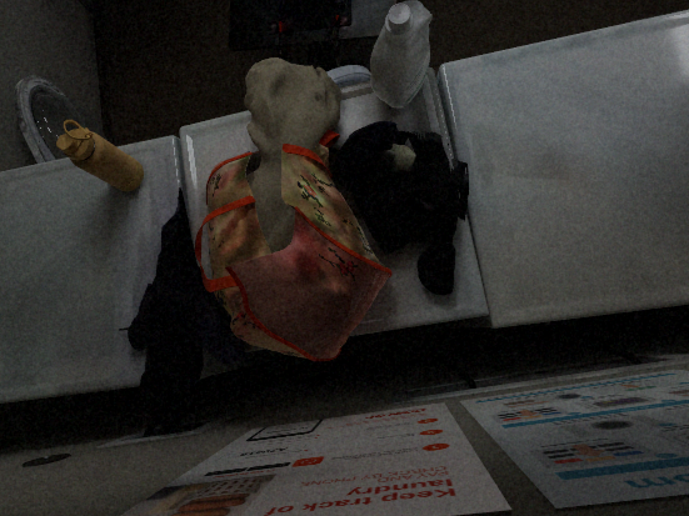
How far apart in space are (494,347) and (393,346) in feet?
1.46

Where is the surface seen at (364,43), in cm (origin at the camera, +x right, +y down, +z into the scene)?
(9.5, -109.7, 251.0)

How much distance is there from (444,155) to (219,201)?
549 millimetres

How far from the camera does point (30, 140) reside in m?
1.71

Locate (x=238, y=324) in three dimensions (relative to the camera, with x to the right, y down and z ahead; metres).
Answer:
(-0.202, 0.125, 0.893)

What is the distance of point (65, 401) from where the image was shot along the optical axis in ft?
6.00

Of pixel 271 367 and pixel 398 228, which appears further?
pixel 271 367

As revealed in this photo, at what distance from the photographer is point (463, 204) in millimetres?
1166

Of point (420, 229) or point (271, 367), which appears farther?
point (271, 367)

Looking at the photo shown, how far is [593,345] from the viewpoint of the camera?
1.31m

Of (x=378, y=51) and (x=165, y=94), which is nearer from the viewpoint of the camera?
(x=378, y=51)

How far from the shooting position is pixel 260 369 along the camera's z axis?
90.84 inches

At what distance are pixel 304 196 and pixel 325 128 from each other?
23.1 cm

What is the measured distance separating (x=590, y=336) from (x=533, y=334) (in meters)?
0.22

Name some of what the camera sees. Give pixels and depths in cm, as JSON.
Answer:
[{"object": "patterned bag", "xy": [276, 310], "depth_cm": 84.4}, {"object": "yellow water bottle", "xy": [114, 166], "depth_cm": 114.0}, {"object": "dark cloth", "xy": [394, 223], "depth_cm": 107.0}, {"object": "dark clothing", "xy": [174, 295], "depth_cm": 104.1}, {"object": "white detergent jug", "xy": [402, 73], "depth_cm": 104.6}]

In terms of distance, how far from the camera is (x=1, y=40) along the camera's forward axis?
72.04 inches

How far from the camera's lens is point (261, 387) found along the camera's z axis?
2281 millimetres

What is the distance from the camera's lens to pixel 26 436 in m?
1.60
